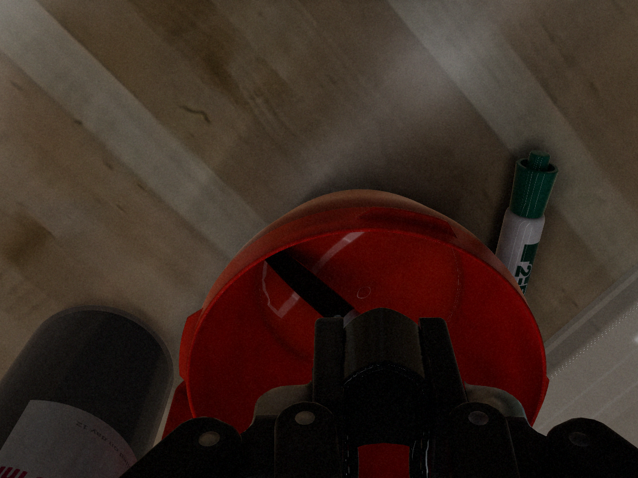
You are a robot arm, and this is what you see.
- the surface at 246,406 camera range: 30.7 cm
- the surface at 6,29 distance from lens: 28.4 cm
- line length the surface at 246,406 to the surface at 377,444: 6.4 cm
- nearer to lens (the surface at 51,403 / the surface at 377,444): the surface at 51,403
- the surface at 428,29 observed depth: 28.0 cm
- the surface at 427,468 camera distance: 16.0 cm
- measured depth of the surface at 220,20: 28.0 cm
